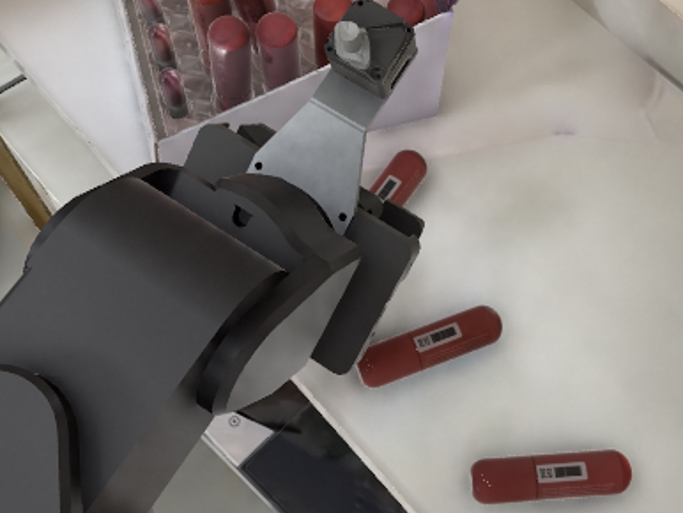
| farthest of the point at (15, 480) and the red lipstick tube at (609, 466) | the red lipstick tube at (609, 466) |
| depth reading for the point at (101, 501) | 229 mm |
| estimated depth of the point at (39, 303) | 240 mm |
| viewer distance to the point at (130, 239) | 246 mm |
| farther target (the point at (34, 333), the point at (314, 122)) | the point at (314, 122) |
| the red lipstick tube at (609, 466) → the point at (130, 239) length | 263 mm |
